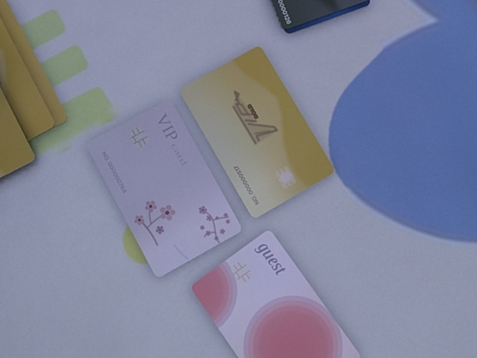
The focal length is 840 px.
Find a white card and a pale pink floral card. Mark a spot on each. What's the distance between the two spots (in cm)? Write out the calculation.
White card: at (291, 329), depth ≈ 45.8 cm
Pale pink floral card: at (176, 186), depth ≈ 47.2 cm
Difference in the image plane ≈ 10.0 cm
Depth difference = 47.2 - 45.8 = 1.4 cm
Distance = sqrt(difference in the image plane^2 + depth difference^2) = sqrt(10.0^2 + 1.4^2) = 10.1 cm
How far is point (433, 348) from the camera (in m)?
0.46
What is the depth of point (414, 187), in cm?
47.8
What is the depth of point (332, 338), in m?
0.46
